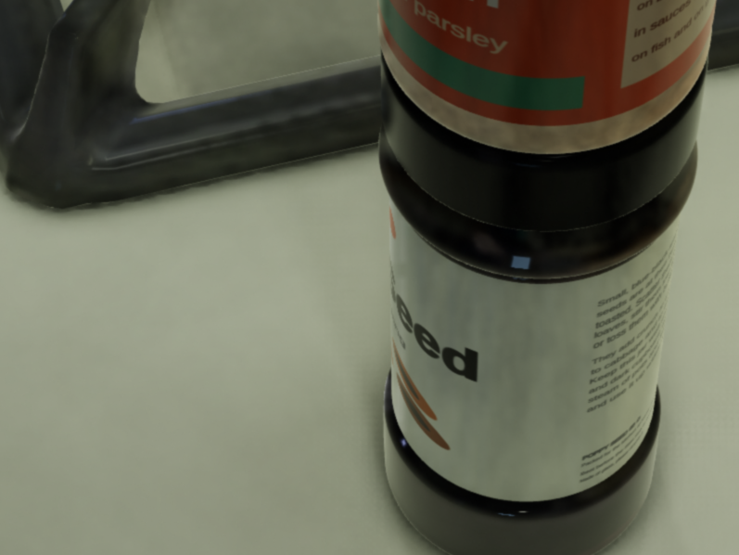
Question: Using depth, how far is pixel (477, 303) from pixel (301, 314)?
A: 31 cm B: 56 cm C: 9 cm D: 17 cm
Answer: C: 9 cm

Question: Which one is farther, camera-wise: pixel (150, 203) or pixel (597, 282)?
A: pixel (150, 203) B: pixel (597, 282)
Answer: A: pixel (150, 203)

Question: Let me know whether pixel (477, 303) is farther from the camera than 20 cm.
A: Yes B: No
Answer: A: Yes

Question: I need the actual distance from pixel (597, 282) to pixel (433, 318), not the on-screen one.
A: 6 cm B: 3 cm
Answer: B: 3 cm

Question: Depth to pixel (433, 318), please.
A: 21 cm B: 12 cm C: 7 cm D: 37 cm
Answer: D: 37 cm

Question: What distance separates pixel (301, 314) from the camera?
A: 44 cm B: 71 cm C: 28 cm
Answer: A: 44 cm

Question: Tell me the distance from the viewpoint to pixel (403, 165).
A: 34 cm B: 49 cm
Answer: A: 34 cm

